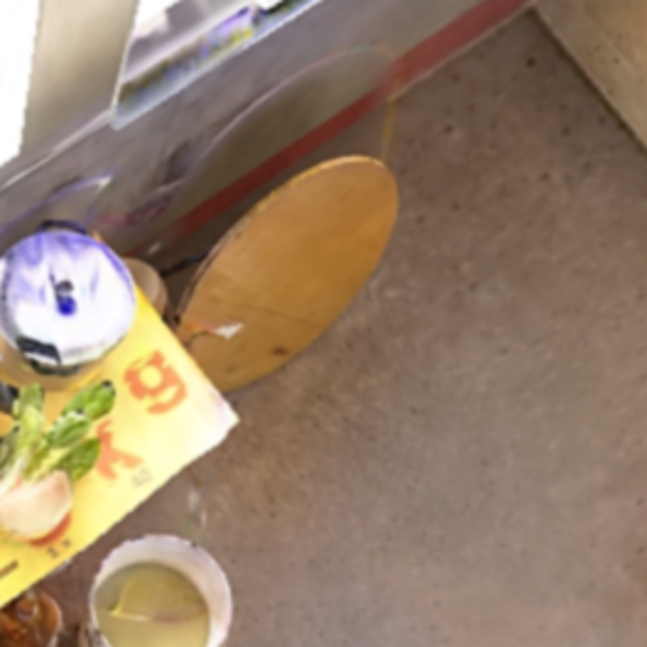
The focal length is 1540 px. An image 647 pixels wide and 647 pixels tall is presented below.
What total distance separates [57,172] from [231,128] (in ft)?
2.036

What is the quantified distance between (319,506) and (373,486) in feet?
0.478

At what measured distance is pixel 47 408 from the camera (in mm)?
3018

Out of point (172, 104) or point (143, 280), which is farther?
point (143, 280)

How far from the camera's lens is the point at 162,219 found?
362.4cm

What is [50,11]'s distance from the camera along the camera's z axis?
2.394m

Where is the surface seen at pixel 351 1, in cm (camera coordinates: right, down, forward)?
(5.5, -67.8, 335.4)

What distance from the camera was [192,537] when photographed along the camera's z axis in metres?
3.540

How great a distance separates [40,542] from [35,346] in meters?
0.381

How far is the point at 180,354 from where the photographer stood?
3179 mm

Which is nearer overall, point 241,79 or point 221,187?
point 241,79

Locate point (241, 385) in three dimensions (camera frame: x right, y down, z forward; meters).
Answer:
(-0.196, 0.149, 3.698)

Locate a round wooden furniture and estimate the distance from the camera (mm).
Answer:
[253, 324], 3531 mm

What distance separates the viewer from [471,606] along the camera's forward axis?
3.645 m

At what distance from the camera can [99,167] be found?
306.9cm

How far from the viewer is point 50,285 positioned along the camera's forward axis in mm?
2904

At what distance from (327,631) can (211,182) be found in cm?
108.1

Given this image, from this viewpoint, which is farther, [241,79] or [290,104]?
[290,104]
